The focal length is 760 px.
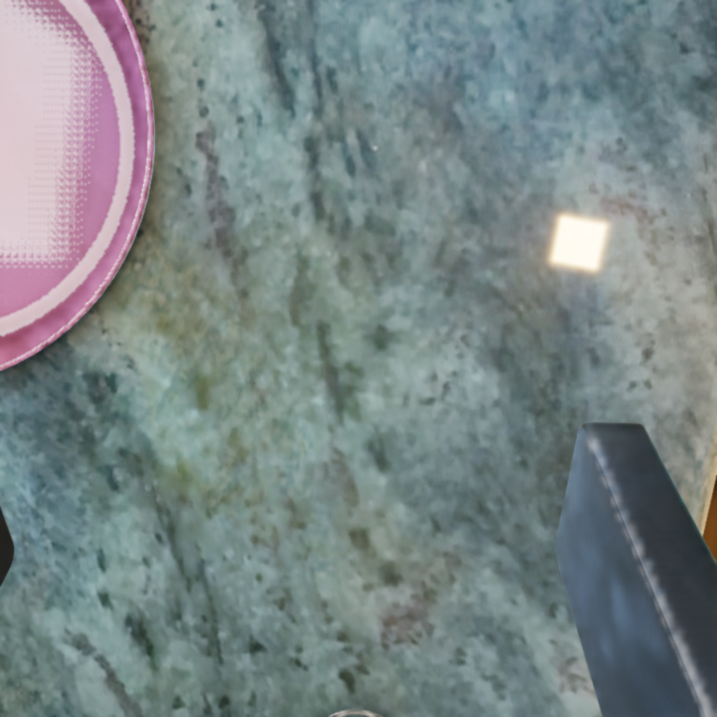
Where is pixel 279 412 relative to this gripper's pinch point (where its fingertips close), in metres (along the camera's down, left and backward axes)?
(0.010, 0.022, -0.203)

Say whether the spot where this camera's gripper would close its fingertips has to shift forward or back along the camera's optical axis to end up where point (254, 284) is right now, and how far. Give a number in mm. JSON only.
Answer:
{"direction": "forward", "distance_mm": 198}

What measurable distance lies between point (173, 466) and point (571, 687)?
0.601 feet

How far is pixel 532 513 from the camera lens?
29.7cm

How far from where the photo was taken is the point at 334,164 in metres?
0.286

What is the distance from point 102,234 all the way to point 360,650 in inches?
7.64

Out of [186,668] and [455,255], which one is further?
[186,668]

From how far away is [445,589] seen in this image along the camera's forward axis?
30.2 cm

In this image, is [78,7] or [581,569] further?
[78,7]

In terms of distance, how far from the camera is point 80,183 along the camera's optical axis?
0.947ft

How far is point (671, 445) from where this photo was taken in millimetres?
291

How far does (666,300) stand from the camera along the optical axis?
0.936 feet

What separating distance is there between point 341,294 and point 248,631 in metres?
0.142

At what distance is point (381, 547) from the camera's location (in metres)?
0.302

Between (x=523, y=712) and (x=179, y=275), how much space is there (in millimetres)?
223

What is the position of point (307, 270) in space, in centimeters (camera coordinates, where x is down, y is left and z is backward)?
(-3.4, 2.0, -29.1)

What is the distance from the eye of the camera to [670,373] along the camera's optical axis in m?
0.288

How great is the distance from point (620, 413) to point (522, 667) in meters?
0.110

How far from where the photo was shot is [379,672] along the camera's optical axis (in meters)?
0.307

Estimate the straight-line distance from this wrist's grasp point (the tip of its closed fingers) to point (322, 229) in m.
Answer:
0.203

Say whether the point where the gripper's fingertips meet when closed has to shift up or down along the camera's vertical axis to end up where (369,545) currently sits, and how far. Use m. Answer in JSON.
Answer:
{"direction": "down", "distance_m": 0.063}

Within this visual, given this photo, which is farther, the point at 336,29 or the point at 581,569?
the point at 336,29

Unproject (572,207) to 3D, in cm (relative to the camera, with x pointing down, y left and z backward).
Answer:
(-5.7, -8.0, -28.3)

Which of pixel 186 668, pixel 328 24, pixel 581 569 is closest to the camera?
pixel 581 569

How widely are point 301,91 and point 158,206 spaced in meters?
0.070

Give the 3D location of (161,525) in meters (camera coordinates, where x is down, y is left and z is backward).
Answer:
(0.067, 0.080, -0.305)

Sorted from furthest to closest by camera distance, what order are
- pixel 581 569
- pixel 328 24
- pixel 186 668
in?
pixel 186 668 > pixel 328 24 > pixel 581 569
